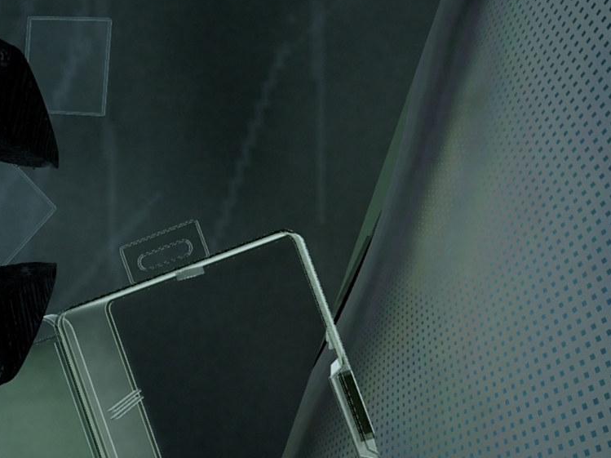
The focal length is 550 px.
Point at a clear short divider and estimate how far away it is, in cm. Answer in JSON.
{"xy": [79, 43], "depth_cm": 29.0}
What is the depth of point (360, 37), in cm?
26.6
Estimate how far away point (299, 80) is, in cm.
27.1
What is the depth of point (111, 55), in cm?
28.9
